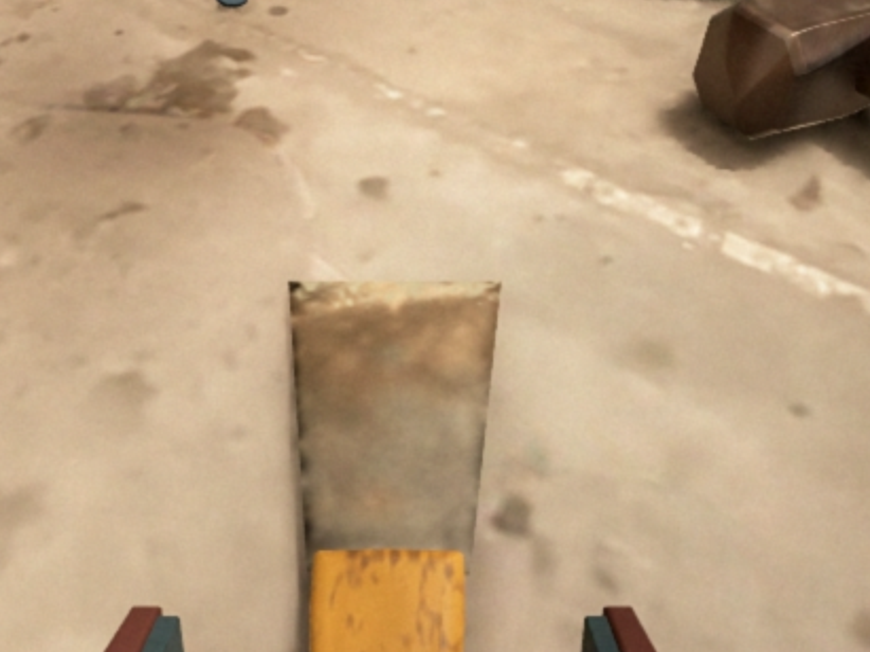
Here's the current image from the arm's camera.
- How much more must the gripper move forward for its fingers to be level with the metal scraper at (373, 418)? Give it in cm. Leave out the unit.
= 7.5
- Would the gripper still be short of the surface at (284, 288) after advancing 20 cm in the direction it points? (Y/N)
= N
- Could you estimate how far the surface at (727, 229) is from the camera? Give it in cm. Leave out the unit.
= 23.7
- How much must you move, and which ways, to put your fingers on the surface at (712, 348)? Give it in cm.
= right 8.6, up 1.6, forward 9.8
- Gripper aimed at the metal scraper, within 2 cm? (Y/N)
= Y
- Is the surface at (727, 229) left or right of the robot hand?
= right
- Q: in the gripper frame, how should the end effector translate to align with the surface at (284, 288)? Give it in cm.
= left 3.1, up 2.8
